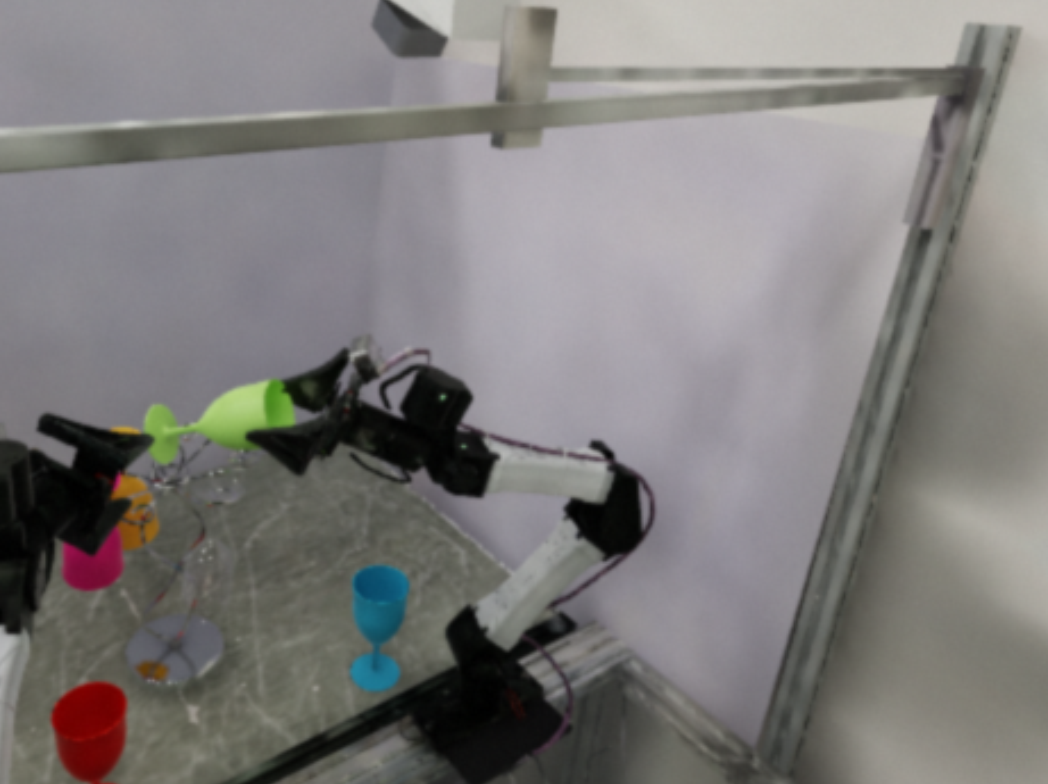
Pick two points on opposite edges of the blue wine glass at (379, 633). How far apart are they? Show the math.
Actual size ≈ 18.4 cm
Endpoints: (378, 690), (381, 566)
Size in pixels = √((381 − 378)² + (690 − 566)²) = 124 px
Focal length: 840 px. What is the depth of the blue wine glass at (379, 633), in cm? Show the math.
Distance = focal length × actual size / size in pixels = 840 × 18.4 / 124 = 124.6 cm
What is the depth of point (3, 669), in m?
0.67
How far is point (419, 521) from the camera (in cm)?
164.9
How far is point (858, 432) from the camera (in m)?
1.03
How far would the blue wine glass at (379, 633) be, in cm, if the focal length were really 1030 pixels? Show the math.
Distance = focal length × actual size / size in pixels = 1030 × 18.4 / 124 = 152.8 cm
